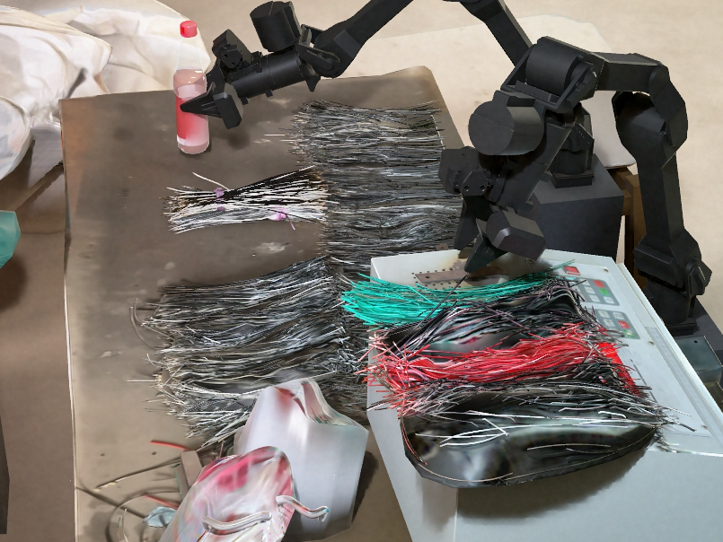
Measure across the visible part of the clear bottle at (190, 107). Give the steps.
Real span ≈ 19.6 cm
Edges: (187, 37), (193, 154)
Span in pixels = √((193 − 187)² + (154 − 37)²) = 117 px
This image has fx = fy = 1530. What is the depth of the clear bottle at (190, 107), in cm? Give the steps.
Distance = focal length × real span / span in pixels = 1530 × 19.6 / 117 = 256.3 cm
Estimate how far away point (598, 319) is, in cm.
174.4
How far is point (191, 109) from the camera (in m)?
2.42
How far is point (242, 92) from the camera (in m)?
2.41
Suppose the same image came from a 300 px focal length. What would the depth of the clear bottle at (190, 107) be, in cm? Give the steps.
Distance = focal length × real span / span in pixels = 300 × 19.6 / 117 = 50.3 cm
